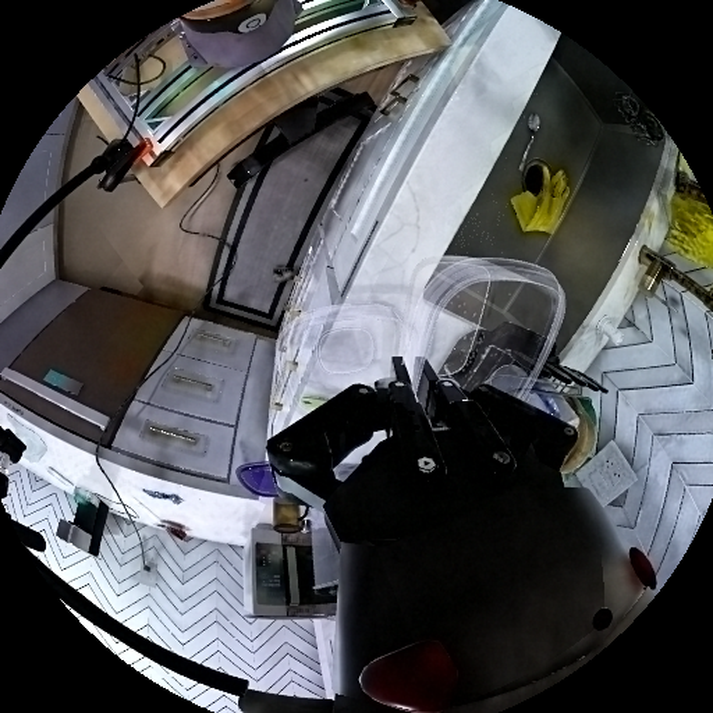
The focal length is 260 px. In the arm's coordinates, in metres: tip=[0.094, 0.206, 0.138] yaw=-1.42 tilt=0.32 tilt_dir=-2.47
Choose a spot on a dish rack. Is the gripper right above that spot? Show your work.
Dish rack: pixel (553, 372)
Where the gripper would land: (364, 281)
Gap right in the picture ≈ 0.217 m
Gap up in the picture ≈ -0.061 m
Picture right, in the arm's axes = (cos(yaw), sin(yaw)) = (cos(-1.42), sin(-1.42)) = (0.150, -0.989)
Picture up, in the arm's axes = (-sin(yaw), cos(yaw)) = (0.989, 0.150)
Move = gap right × picture right + gap up × picture up = 0.217 × (0.150, -0.989) + (-0.061) × (0.989, 0.150) = (-0.028, -0.224) m
Target = tip + move = (0.094, 0.206) + (-0.028, -0.224) = (0.066, -0.018) m
Distance to move = √((-0.028)² + (-0.224)²) = 0.226 m
Lined up (within 0.02 m)? 0.226 ≥ 0.02, so no
